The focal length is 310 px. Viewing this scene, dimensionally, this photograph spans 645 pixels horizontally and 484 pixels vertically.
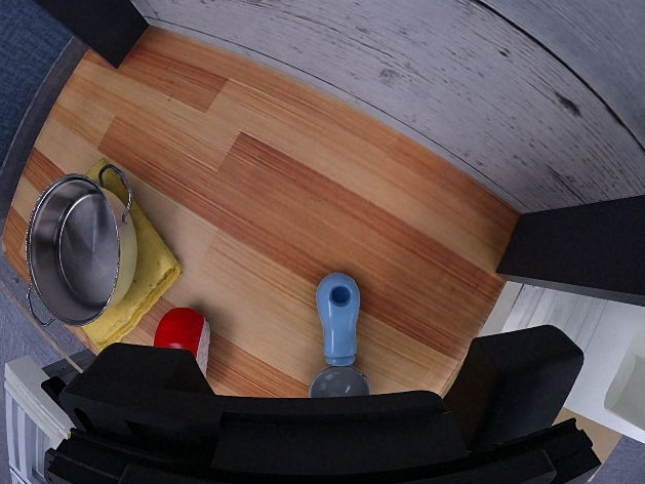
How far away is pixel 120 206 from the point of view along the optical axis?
0.169 metres

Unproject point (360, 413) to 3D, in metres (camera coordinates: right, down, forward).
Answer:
(0.005, 0.021, 0.033)

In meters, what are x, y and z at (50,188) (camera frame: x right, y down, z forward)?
(-0.187, -0.037, 0.154)

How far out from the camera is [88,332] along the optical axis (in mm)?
181

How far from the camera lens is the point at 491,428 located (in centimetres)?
4.2

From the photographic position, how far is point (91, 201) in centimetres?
18.1

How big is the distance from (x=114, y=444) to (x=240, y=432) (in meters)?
0.022

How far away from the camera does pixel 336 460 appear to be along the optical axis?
28mm

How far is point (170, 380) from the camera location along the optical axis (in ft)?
0.132

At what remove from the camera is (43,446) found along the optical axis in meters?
0.229

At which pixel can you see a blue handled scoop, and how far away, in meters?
[346,297], 0.176 meters

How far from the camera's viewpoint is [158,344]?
15.9 centimetres

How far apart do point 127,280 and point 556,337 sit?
0.209m

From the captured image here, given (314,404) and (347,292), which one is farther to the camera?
(347,292)

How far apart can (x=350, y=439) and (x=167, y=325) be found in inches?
6.48

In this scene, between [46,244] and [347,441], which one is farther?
[46,244]

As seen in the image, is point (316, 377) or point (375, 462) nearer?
point (375, 462)

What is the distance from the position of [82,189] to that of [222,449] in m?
0.226

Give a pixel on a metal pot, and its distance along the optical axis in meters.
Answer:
[72, 276], 0.180 meters
